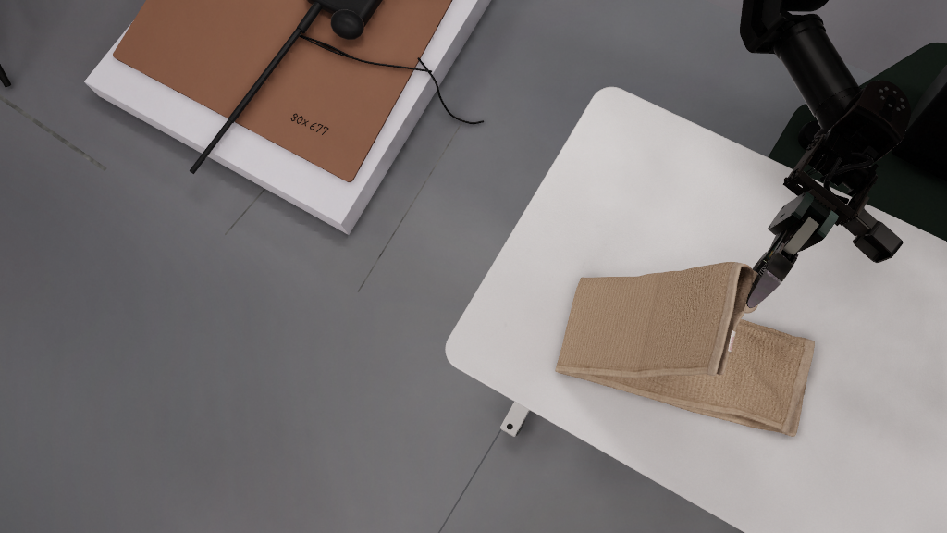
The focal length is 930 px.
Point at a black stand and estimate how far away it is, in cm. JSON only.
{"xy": [353, 23], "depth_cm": 249.4}
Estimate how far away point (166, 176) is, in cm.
261.9
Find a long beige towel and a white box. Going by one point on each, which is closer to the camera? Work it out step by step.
Long beige towel: pixel (717, 372), depth ≈ 122.4 cm
White box: pixel (345, 200), depth ≈ 244.4 cm
Depths: 122.4 < 244.4
Closer to the camera: long beige towel
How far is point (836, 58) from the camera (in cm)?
138.6
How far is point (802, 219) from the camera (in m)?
1.254
